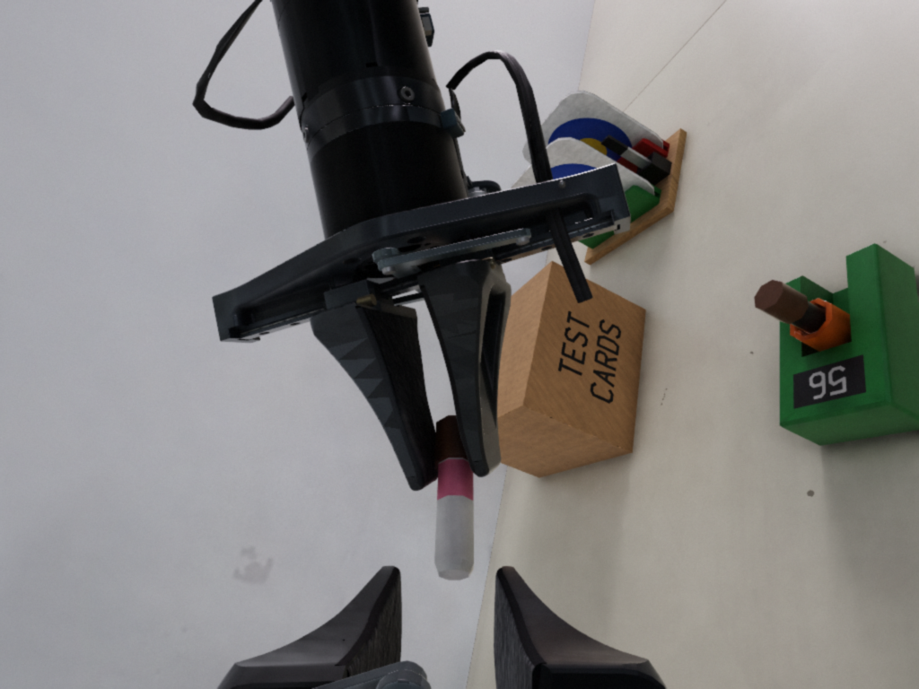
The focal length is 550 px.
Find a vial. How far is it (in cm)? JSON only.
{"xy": [450, 542], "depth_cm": 18.1}
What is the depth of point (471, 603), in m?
0.555
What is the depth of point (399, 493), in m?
0.567
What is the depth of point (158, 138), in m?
0.606
